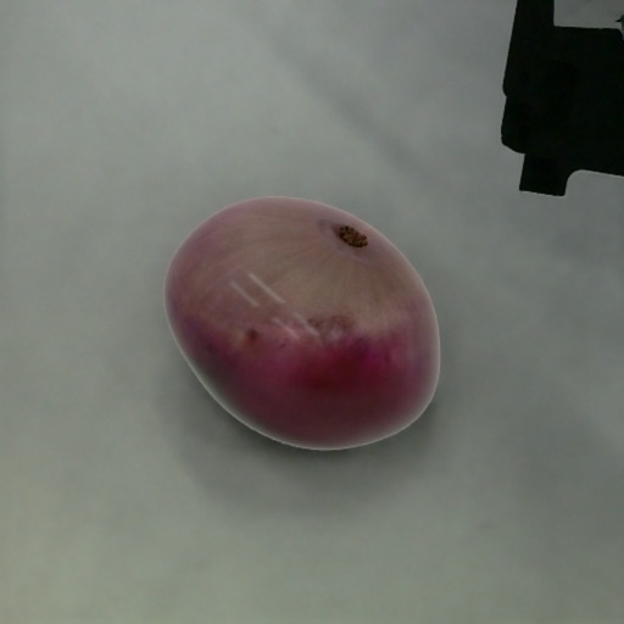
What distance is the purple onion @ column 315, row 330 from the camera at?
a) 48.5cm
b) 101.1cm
a) 48.5cm
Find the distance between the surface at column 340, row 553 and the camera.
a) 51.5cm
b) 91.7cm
a) 51.5cm
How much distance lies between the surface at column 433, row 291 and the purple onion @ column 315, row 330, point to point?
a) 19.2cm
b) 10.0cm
b) 10.0cm
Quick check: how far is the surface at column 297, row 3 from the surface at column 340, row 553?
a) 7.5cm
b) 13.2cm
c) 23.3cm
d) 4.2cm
c) 23.3cm
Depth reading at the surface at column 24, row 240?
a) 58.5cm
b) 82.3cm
a) 58.5cm
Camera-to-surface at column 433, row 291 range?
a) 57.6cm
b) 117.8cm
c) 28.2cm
a) 57.6cm
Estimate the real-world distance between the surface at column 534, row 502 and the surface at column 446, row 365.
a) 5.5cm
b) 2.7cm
a) 5.5cm
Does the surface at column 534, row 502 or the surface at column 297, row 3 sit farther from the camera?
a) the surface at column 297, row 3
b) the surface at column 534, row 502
a) the surface at column 297, row 3
